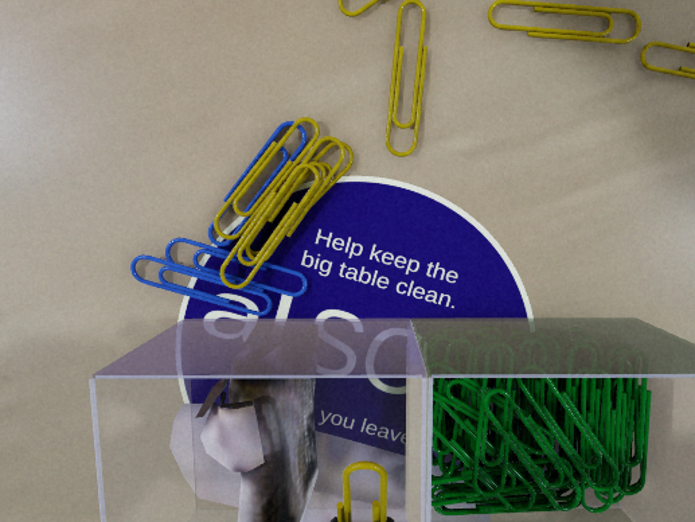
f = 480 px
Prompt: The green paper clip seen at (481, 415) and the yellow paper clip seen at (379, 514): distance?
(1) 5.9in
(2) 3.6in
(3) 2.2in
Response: (3)

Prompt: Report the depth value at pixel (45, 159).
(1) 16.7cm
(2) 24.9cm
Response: (1)

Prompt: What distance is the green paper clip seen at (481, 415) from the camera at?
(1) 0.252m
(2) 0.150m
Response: (2)

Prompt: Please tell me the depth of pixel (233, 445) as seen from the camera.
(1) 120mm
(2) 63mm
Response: (1)

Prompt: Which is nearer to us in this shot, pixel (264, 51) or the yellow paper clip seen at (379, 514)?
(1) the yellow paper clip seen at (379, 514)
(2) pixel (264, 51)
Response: (1)

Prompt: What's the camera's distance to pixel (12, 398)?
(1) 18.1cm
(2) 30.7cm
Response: (1)

